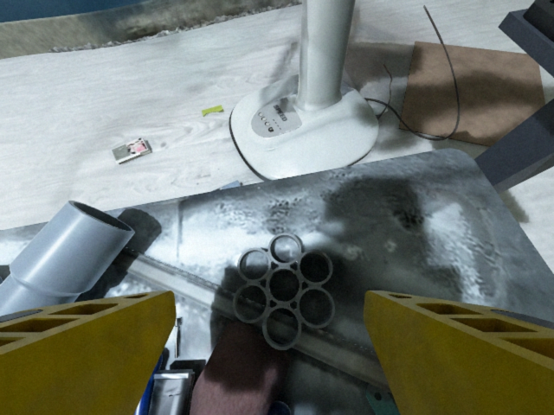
Prompt: Given the hand saw at 172,388 and the blade at 151,272, return the one farther from the camera.
Response: The blade

Prompt: checking depth order, the green strip at 387,409 or the spot at pixel 537,152 nearer the camera?
Response: The green strip at 387,409

Prompt: More than 10 inches between the camera and the spot at pixel 387,122? Yes or no?
Response: Yes

Prompt: Would you say the spot at pixel 203,159 lies more than 13 inches from where the camera is? Yes or no?
Response: Yes

Prompt: Taking 6 inches as the threshold, is the spot at pixel 497,179 beyond it from the camera? Yes or no?
Response: Yes

Prompt: I'd like the distance from the camera to the spot at pixel 350,325.
Response: Approximately 4.7 inches

Prompt: Report the depth value at the spot at pixel 146,143.
Response: Approximately 22.2 inches

